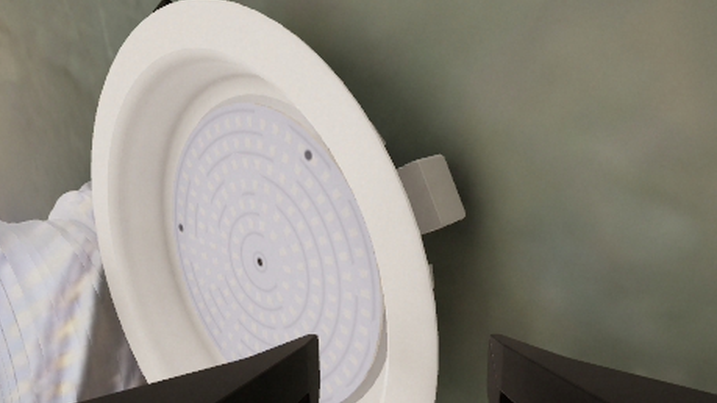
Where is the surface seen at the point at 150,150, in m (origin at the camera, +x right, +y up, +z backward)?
(-0.079, 0.019, -0.224)

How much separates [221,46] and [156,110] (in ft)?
0.198

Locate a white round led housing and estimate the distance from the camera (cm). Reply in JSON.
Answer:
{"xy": [233, 52], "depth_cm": 15.8}

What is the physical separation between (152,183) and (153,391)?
0.174 meters

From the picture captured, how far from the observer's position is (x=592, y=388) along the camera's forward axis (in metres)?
0.069

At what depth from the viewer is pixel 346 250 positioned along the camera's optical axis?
172 millimetres

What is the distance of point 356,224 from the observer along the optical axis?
16.7 cm

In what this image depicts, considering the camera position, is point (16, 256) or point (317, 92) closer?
point (317, 92)

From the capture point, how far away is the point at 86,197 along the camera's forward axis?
0.924ft

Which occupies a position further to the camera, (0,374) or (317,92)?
(0,374)

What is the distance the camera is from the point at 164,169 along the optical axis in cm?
23.2

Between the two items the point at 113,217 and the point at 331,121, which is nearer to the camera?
the point at 331,121

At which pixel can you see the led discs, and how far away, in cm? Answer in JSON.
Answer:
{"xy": [64, 360], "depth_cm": 23.1}

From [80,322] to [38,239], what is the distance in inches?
1.68

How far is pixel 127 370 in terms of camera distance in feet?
0.827

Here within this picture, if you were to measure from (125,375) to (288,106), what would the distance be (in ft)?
0.490

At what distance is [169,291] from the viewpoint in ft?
0.798

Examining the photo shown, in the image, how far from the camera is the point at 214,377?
0.260 ft

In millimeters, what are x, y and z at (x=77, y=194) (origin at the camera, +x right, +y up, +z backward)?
(-136, 3, -288)
